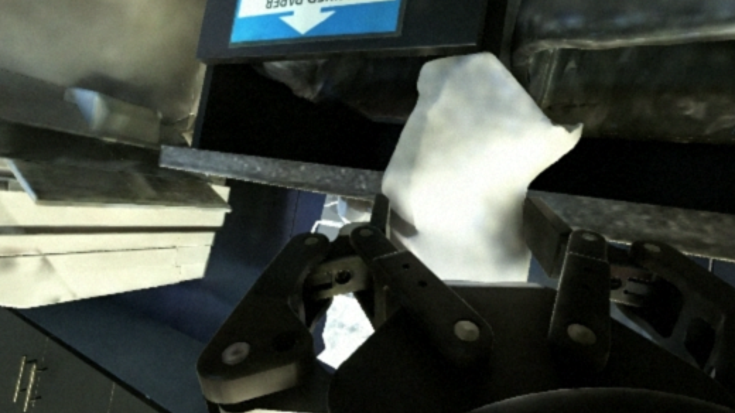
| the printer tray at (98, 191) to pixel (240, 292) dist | 87.7cm |
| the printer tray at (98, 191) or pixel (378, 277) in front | pixel (378, 277) |
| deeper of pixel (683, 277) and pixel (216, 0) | pixel (216, 0) |
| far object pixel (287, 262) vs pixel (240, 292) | pixel (240, 292) |
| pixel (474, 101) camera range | 11.2cm |
